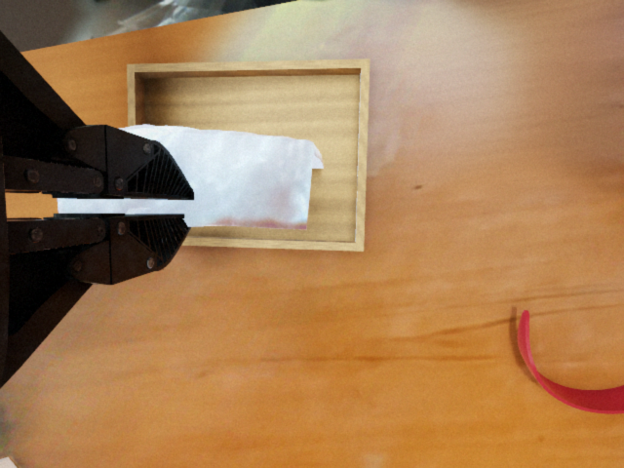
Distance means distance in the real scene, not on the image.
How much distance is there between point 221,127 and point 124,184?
0.25 m

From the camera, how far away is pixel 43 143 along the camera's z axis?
103 millimetres

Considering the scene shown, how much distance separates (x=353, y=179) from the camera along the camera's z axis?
0.35 metres

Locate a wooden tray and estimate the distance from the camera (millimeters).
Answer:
(363, 117), 332 millimeters

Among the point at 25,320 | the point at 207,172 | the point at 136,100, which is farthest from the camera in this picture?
the point at 136,100

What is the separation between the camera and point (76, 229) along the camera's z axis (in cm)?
10.7

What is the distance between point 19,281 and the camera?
99mm

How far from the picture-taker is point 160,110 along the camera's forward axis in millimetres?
370

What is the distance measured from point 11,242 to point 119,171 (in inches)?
1.97

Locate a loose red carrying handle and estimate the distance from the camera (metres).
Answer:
(589,402), 0.338 metres

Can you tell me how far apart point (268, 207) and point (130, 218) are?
0.235 feet

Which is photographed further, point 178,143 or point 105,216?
point 178,143

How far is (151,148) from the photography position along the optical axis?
14.9 cm

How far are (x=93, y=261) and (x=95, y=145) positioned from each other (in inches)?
1.50

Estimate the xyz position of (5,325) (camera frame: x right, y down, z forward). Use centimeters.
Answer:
(-6.2, 1.8, 7.1)

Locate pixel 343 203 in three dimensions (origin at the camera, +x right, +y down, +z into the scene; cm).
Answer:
(3.2, -3.1, 35.7)

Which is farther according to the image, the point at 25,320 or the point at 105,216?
the point at 105,216

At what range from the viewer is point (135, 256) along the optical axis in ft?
0.45

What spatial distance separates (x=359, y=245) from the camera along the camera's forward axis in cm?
34.1
